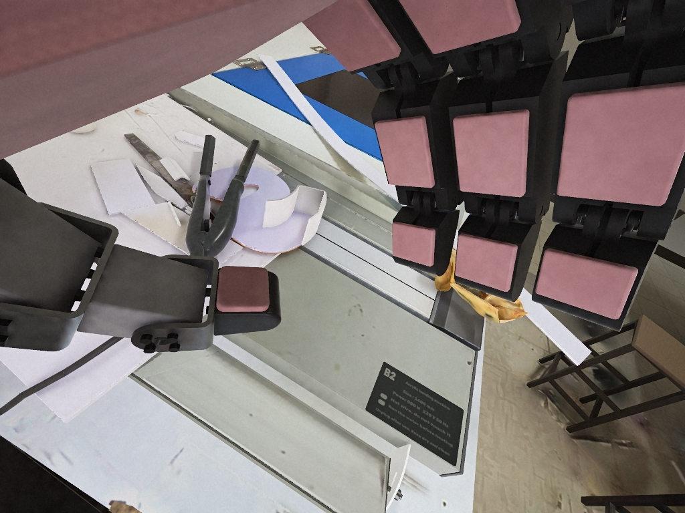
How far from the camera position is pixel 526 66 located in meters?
0.087

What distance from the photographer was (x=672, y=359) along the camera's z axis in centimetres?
120.3

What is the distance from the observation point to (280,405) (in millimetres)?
316

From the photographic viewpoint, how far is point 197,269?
125 mm

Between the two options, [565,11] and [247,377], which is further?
[247,377]

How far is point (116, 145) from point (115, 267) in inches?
18.75

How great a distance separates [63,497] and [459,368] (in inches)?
36.07

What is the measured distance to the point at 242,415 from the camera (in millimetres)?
286

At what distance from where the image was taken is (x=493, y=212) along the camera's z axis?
120 millimetres

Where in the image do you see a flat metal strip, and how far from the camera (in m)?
[150,154], 0.449 m

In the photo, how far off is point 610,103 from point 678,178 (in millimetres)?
25

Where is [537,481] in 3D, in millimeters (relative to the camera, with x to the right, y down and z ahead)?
(912, 1053, 1336)

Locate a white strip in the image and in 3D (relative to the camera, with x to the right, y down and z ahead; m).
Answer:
(366, 167), at (0.056, -0.211, 0.674)

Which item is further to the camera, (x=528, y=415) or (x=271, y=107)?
(x=528, y=415)

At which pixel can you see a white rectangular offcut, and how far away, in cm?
(118, 188), 39.0 cm

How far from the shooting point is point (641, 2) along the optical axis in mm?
61

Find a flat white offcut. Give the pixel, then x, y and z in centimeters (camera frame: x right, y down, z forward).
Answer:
(154, 222), at (-24.4, -4.4, 37.1)

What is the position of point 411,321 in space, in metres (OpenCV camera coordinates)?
(0.096, 0.091, 0.397)

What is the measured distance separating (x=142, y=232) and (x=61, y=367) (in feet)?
0.557

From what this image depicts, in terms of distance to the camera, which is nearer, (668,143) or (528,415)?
(668,143)

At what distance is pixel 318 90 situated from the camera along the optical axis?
99.7cm
